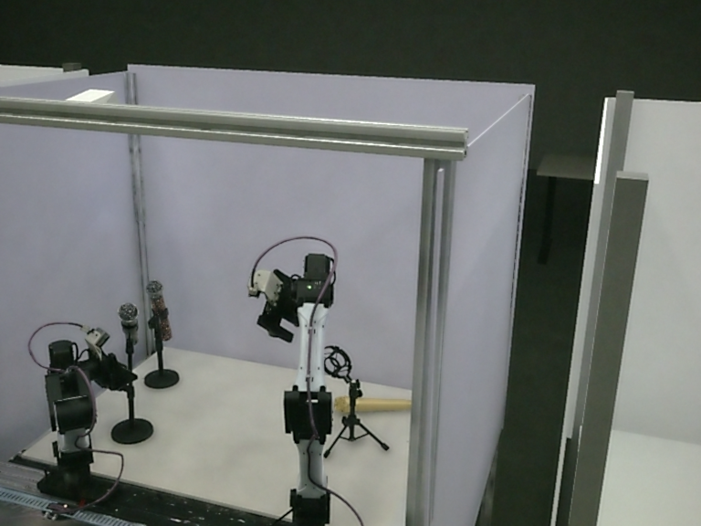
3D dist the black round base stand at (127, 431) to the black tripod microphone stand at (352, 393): 0.6m
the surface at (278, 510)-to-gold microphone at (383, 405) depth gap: 0.4m
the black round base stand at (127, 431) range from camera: 2.1m
